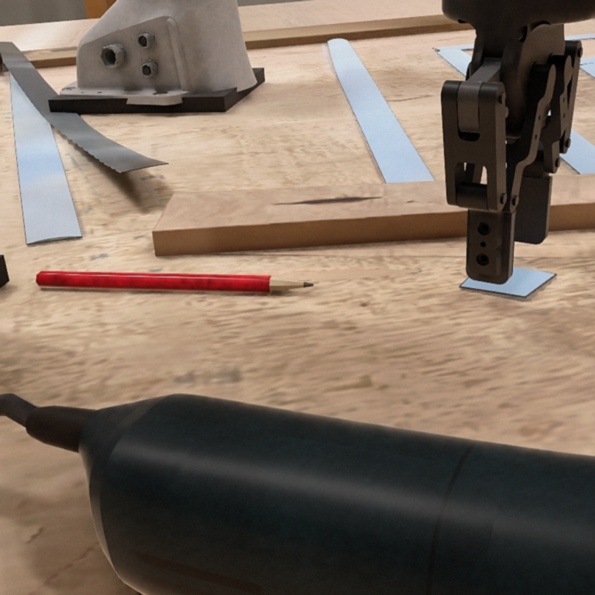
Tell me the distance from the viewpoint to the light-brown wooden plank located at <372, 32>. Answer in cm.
130.6
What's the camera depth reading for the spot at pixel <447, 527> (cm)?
18.7
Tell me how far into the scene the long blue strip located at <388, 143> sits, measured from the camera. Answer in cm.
70.2
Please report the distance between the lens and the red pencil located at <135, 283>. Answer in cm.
46.1
